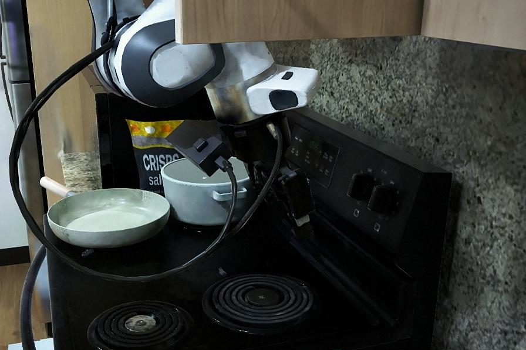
The physical width of the range knob at 385,196 comes out to 0.04 meters.
The vector from the frying pan at 108,207 to the freezer door at 17,69 has a length of 0.96 meters.
From the lens, the freezer door at 17,69 is about 2.24 meters away.
Weighing the frying pan at 108,207 against the range knob at 385,196 for camera distance, the nearer is the range knob.
